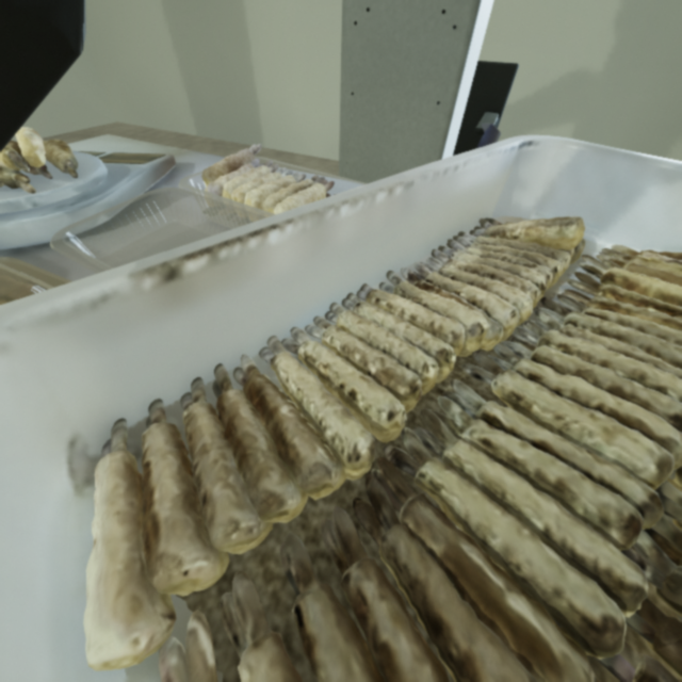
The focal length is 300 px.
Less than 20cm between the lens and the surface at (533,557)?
yes
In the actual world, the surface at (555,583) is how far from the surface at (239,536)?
10.3cm
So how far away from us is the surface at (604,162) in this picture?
25.5cm
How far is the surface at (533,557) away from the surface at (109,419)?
17.7cm
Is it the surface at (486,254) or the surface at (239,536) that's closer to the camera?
the surface at (239,536)
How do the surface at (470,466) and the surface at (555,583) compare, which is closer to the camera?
the surface at (555,583)
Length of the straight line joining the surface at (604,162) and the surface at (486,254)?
13.7cm
